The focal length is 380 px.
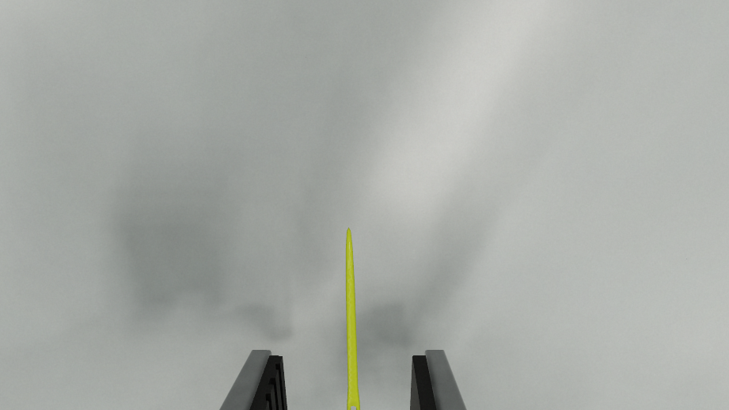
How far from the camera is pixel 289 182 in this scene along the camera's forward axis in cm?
9.9

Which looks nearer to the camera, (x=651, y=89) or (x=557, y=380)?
(x=651, y=89)

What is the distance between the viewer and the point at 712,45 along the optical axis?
0.09 m

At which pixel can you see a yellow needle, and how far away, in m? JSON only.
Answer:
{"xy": [354, 377], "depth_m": 0.115}

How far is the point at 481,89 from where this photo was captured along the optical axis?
0.296 feet

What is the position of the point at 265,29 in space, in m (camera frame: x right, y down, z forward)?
(-0.023, -0.040, 0.087)

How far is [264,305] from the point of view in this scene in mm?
111

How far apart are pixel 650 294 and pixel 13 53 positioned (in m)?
0.18

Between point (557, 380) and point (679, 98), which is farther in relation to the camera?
point (557, 380)

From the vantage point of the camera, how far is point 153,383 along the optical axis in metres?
0.12

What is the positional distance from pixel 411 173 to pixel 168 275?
7.5cm

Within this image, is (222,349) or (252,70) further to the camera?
(222,349)

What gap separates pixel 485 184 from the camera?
9.8 centimetres

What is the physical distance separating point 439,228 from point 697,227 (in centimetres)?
7.0

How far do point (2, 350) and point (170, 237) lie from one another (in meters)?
0.07

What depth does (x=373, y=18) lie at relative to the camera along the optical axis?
0.09 m

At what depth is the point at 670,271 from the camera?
0.10 metres

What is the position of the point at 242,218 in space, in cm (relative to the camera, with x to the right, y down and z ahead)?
(-3.3, 0.4, 10.2)
